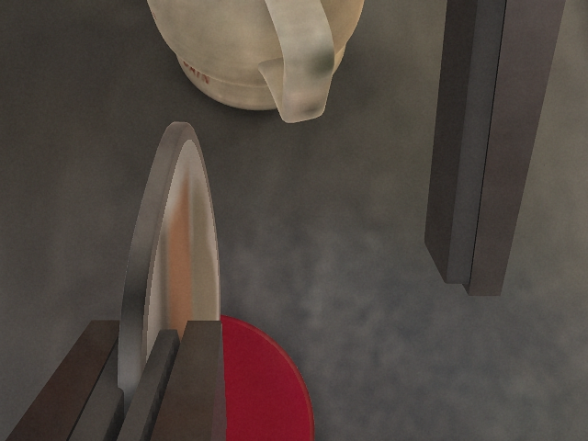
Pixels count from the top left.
how far is it the fridge magnet at (182, 220) to pixel (84, 384)
Give it in millimetres.
approximately 29 millimeters
I'd like the distance from the camera to the fridge magnet at (182, 220). Give it in millimetres.
approximately 85 millimeters
Which of pixel (190, 377) or pixel (222, 60) is the shorter distance from the camera?
pixel (190, 377)
For this image, determine the depth of pixel (84, 384). Give it in millimetres.
approximately 62 millimeters
